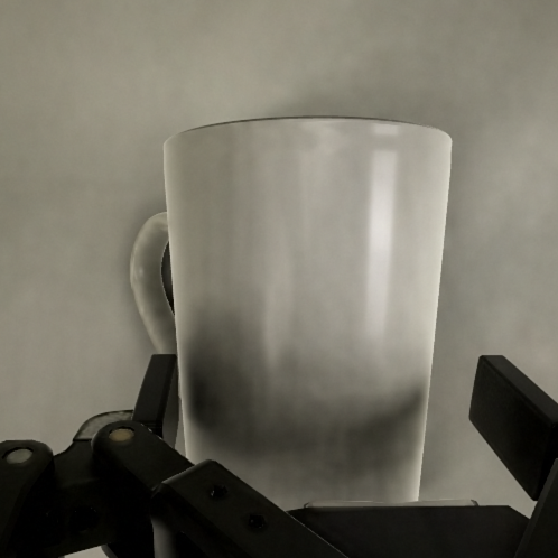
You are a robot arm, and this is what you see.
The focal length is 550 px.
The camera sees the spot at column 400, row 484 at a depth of 14.9 centimetres.
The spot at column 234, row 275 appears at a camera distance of 13.5 centimetres.
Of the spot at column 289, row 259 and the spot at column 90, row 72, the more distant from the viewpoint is the spot at column 90, row 72.
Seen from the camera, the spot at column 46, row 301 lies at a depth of 23.3 centimetres.
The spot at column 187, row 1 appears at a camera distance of 22.0 centimetres.
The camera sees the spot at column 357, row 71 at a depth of 20.7 centimetres.
